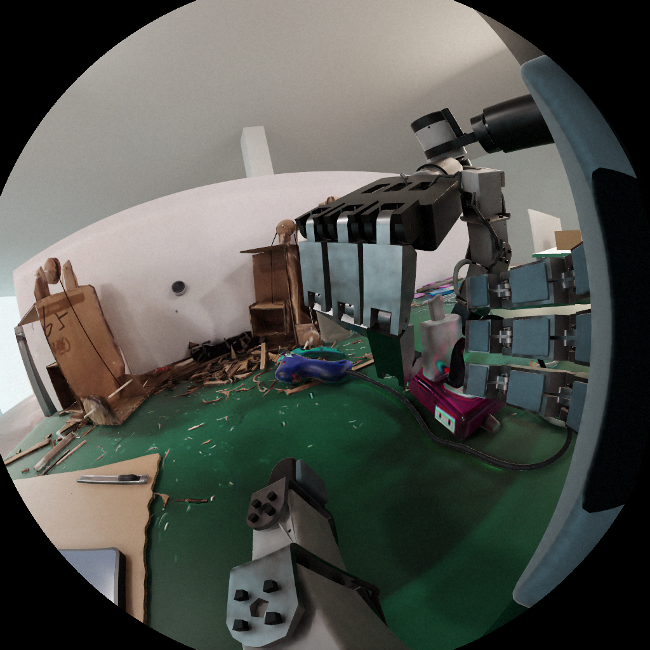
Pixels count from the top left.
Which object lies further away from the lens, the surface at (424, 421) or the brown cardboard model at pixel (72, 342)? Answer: The brown cardboard model at pixel (72, 342), it's more distant.
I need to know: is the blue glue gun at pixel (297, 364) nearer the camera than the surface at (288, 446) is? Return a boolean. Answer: false
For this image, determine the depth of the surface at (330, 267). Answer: It's roughly 16.9 centimetres from the lens.
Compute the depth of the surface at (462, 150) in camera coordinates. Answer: About 25.7 centimetres from the camera.
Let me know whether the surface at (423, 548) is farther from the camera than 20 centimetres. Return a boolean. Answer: false
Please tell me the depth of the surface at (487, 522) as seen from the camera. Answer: The surface at (487, 522) sits about 8.4 centimetres away.
